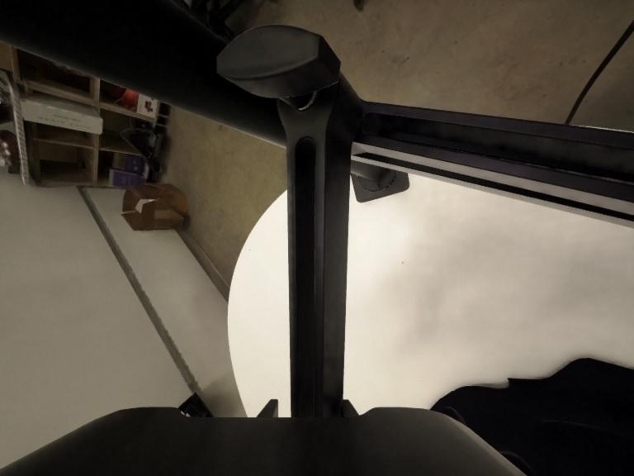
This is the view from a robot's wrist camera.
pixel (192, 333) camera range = 131.2 cm.
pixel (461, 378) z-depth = 27.6 cm.
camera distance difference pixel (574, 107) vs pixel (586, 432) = 12.1 cm.
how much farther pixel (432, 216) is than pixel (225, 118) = 18.6 cm.
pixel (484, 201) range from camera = 23.9 cm.
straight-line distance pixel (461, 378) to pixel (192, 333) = 150.3 cm.
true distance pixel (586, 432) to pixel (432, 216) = 25.2 cm.
